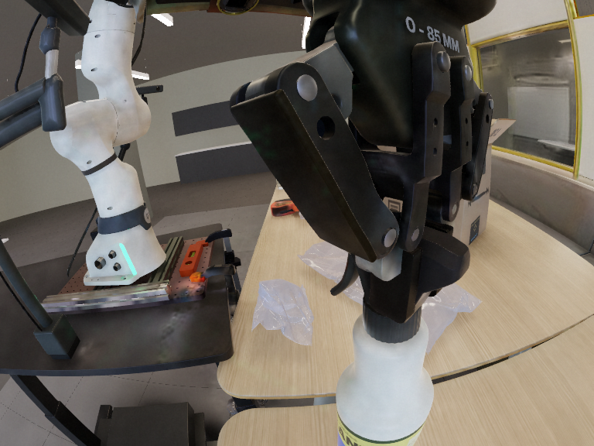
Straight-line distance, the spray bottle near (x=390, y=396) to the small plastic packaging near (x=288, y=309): 0.301 metres.
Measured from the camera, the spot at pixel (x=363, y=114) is 0.078 metres away.
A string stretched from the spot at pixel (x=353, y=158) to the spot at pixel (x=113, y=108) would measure 0.573 metres.
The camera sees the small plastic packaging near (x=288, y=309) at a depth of 0.420 metres.
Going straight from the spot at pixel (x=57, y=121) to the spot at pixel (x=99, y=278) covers 0.430 metres.
